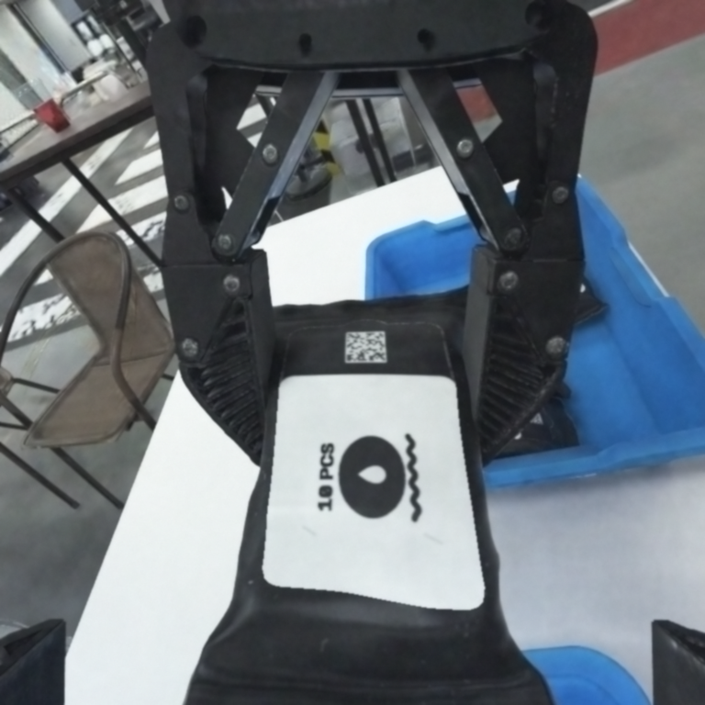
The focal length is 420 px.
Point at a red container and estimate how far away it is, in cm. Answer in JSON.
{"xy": [37, 103], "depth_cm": 131.8}
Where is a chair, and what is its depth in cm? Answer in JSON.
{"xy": [96, 261], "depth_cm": 132.1}
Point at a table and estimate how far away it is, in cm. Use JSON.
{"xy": [48, 152], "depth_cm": 127.2}
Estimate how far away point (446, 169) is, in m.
0.123
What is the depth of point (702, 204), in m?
1.418
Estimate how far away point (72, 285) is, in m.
1.387
